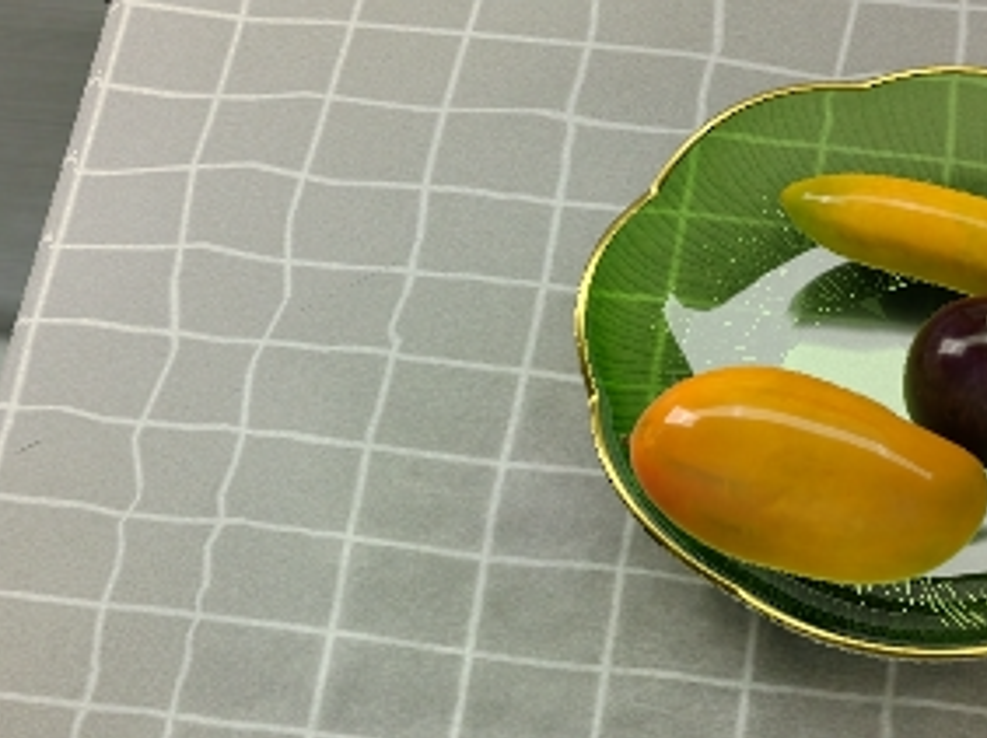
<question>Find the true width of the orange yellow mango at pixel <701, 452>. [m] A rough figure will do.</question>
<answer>Approximately 0.06 meters.</answer>
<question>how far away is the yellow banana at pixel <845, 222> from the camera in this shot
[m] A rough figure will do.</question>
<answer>Approximately 1.04 meters.</answer>
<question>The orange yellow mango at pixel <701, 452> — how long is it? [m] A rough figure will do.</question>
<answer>Approximately 0.12 meters.</answer>
